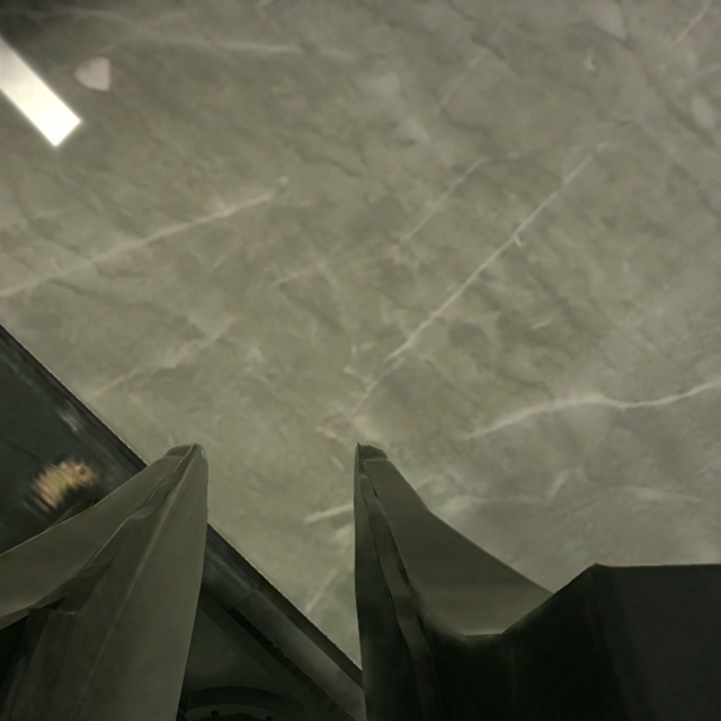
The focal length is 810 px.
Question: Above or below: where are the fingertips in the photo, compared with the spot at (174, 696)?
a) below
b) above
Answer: b)

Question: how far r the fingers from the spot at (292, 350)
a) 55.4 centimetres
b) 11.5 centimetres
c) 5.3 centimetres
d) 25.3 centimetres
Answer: b)

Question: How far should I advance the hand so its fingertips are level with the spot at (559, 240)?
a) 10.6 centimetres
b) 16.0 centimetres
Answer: a)

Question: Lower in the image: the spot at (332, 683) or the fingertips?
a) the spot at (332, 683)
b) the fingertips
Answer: a)

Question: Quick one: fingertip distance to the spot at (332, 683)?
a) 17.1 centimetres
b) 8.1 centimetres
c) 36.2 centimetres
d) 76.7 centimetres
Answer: a)

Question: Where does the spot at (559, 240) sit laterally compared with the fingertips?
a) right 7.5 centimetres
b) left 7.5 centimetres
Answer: a)

